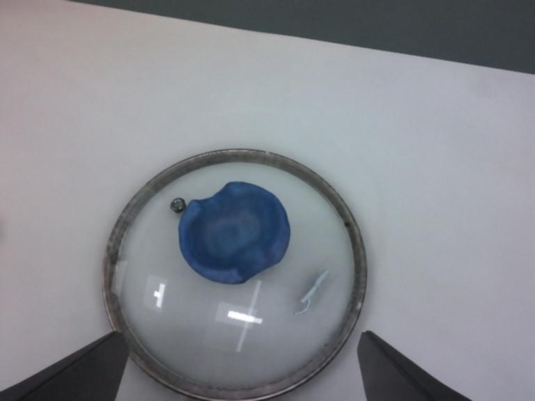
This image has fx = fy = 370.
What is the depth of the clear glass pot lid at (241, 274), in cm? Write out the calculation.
Physical size ≈ 16.9 cm
Edge pixels: (101, 274), (367, 274)
Size in the image = 367 - 101 = 266 px
Distance from the camera = focal length × physical size / size in the image = 370 × 16.9 / 266 = 23.5 cm
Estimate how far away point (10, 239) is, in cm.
25.0
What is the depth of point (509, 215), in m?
0.27
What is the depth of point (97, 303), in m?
0.23
